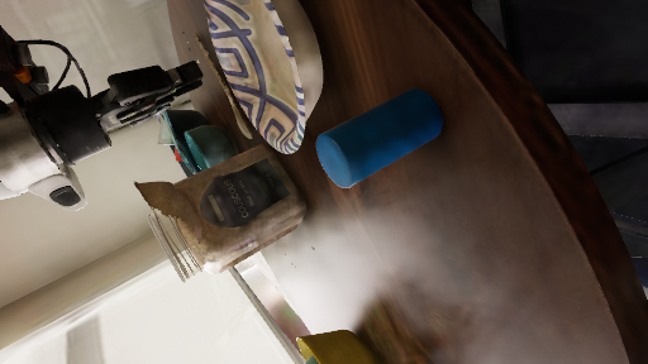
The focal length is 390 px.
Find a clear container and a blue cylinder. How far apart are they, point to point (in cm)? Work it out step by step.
Clear container: pixel (249, 221), depth: about 41.7 cm
Blue cylinder: pixel (375, 133), depth: about 18.3 cm
Offset in the image plane: about 12.1 cm
Depth offset = 41.7 - 18.3 = 23.4 cm
Straight-line distance = sqrt(offset in the image plane^2 + depth offset^2) = sqrt(12.1^2 + 23.4^2) = 26.3 cm
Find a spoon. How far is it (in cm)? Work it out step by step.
Pixel: (242, 123)
Edges: (196, 33), (249, 139)
Size in the image = sqrt((249 - 196)^2 + (139 - 33)^2) = 119 px
Actual size: about 14.3 cm
Distance = focal length * actual size / size in the image = 390 * 14.3 / 119 = 46.9 cm
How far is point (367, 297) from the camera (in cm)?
42.2
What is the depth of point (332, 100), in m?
0.287
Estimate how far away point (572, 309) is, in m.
0.187
